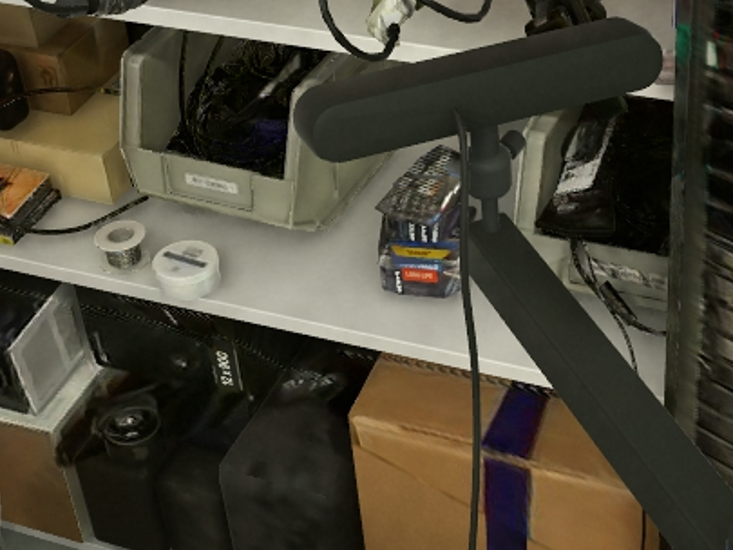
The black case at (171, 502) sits 1.80 m from the camera.
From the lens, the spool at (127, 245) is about 1.58 m away.
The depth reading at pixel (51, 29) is 1.72 m.
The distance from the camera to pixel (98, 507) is 1.84 m.
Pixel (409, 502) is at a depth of 1.60 m.
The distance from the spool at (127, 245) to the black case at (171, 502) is 0.36 m.
